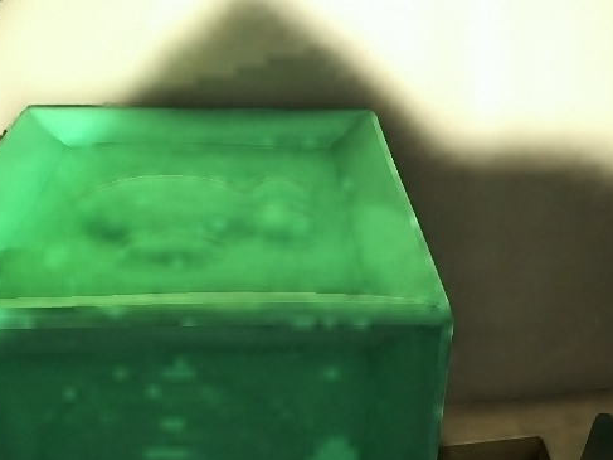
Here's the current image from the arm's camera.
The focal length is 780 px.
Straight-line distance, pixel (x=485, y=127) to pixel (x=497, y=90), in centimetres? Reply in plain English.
About 0.6 centimeters.
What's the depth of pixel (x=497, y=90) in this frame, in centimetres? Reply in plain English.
The depth is 11.7 centimeters.
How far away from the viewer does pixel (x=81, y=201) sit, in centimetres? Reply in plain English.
Roughly 9.3 centimeters from the viewpoint.
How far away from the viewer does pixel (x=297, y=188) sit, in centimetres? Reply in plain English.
It's about 9.9 centimeters away.
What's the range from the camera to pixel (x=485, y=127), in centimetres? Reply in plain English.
Maybe 12.0 centimeters.
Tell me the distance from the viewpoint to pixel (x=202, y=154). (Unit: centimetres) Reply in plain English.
Approximately 10.8 centimeters.
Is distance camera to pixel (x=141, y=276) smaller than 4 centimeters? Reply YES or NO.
NO
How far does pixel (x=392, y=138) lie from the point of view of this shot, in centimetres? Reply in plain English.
12.0 centimeters from the camera.
